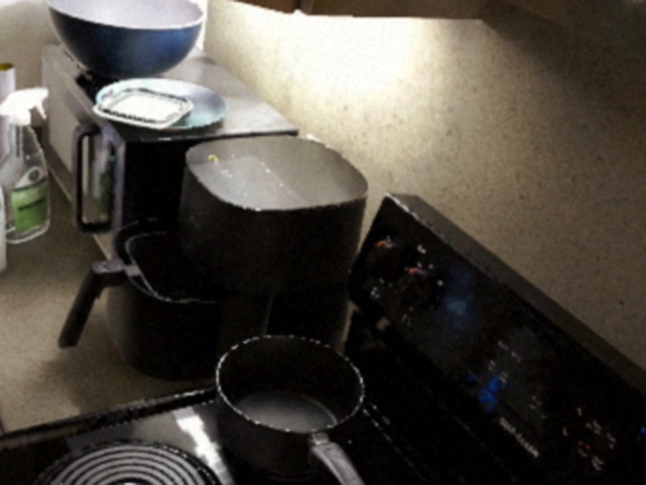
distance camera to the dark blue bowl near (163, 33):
149 centimeters
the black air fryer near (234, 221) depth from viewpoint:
120 centimeters
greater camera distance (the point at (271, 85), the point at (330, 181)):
the point at (271, 85)
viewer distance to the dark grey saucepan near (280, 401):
119 centimeters
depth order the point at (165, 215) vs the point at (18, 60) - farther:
the point at (18, 60)
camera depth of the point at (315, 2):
99 centimeters
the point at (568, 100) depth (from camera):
103 centimeters
